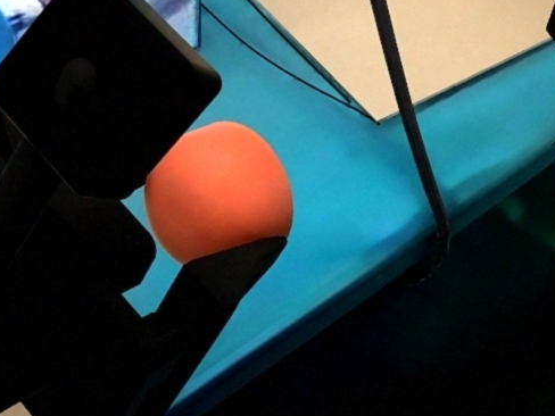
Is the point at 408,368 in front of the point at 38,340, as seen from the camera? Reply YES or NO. NO
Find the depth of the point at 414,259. 52.7 cm
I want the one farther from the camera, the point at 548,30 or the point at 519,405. the point at 519,405
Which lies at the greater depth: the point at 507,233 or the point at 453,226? the point at 507,233
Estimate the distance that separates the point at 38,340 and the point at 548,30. 31.0 cm
